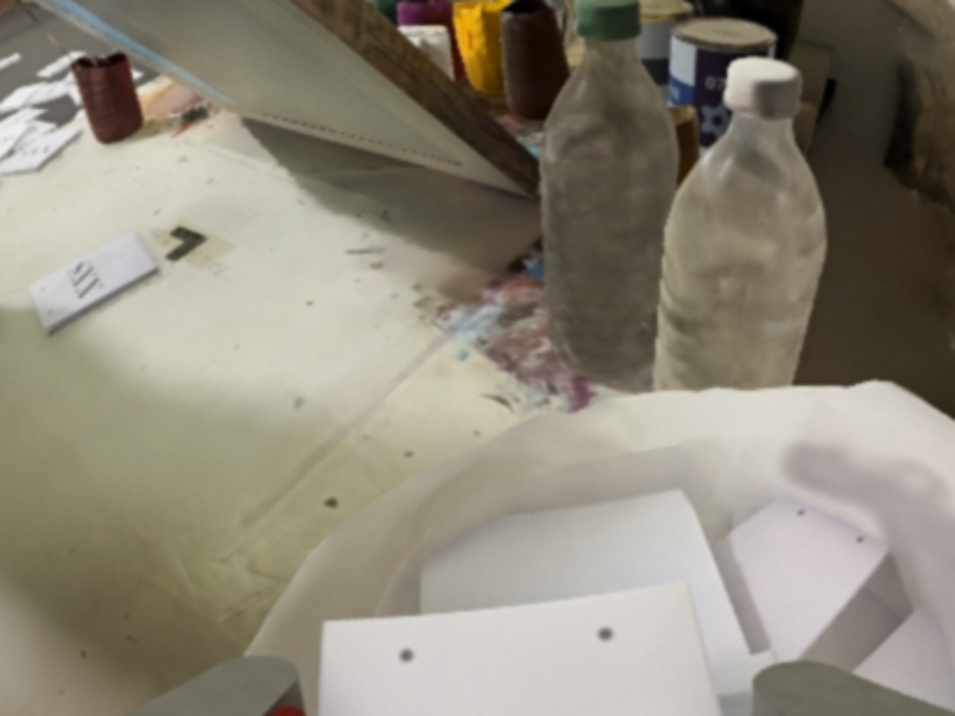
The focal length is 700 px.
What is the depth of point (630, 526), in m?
0.25
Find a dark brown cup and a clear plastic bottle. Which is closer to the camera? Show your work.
Dark brown cup: at (526, 80), depth ≈ 66.7 cm
Clear plastic bottle: at (726, 289), depth ≈ 28.7 cm
Comparison: 28.7 < 66.7
Closer: clear plastic bottle
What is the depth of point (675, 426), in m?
0.28
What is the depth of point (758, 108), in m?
0.26
